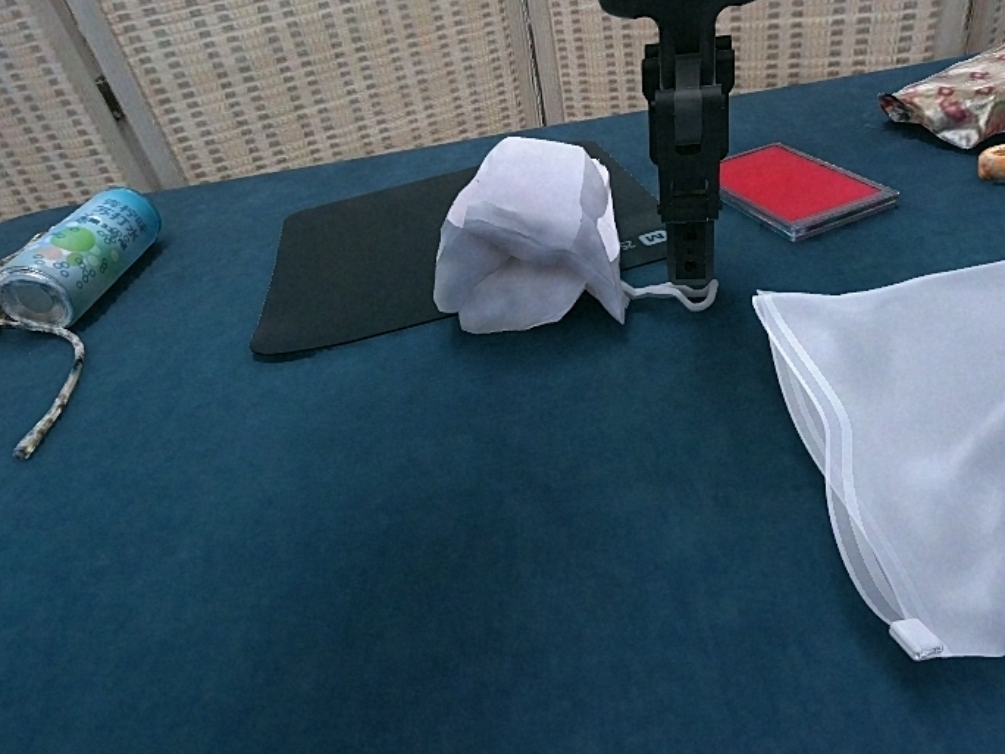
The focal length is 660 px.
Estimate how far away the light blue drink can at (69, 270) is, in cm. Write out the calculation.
Real size: about 14.7 cm
Opposite edges: (10, 316), (154, 205)
Size in the image = sqrt((154 - 10)^2 + (316 - 205)^2) = 182 px
Depth = focal length * real size / size in the image = 660 * 14.7 / 182 = 53.3 cm
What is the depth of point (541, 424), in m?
0.32
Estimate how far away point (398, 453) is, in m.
0.32
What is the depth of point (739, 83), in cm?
77.9
